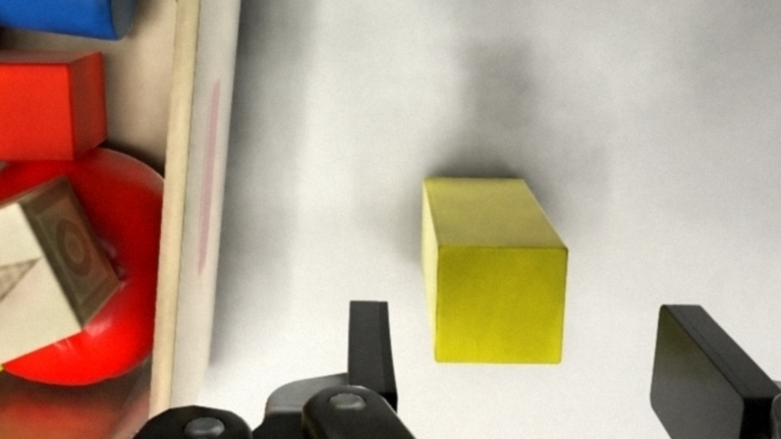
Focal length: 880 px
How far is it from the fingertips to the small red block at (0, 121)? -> Approx. 13.2 cm
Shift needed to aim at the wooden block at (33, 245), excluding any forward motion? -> Left 9.6 cm, then up 1.6 cm
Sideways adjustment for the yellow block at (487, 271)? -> Left 0.2 cm
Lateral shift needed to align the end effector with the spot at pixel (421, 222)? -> Left 1.2 cm
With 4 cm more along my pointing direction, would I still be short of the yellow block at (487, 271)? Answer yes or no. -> No
